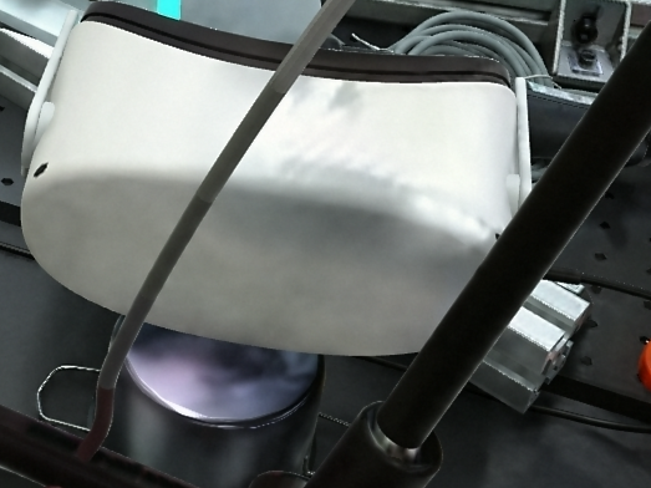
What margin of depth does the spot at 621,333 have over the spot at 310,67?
About 15.2 centimetres.

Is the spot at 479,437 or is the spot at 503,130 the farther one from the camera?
the spot at 479,437

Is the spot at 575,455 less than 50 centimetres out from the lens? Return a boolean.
False

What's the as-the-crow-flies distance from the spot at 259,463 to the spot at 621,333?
About 20.7 centimetres, straight-line.

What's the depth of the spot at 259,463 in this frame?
I'd estimate 57.0 centimetres.

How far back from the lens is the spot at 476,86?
I'd estimate 56.0 centimetres.

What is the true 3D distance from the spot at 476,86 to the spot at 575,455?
18.0 centimetres

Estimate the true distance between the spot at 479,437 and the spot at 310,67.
19.3 centimetres

